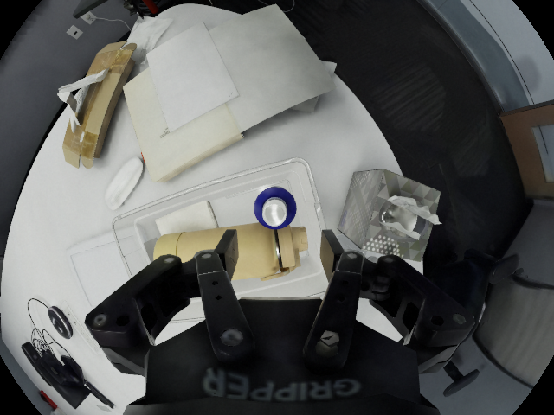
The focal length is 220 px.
How far away does the brown cardboard box at (89, 111) sit from the point where this was shot in centimeters? Leave out the unit.
=> 31.0
Camera-to-white paper sheet at (193, 85) range in centimeters? Leave out the unit.
=> 32.7
i need the depth for point (121, 131)
(Unit: centimeters) Leave out the unit.
=> 37.8
How distant is the white paper sheet at (193, 85) from the brown cardboard box at (89, 111) in centimeters? Leave out the unit.
=> 25.6
Compare the depth of point (454, 226) and point (453, 376); which is closer to the camera?
=> point (453, 376)
In this picture, how far from the camera is point (365, 30) in centimeters? Leave out the unit.
=> 99.6
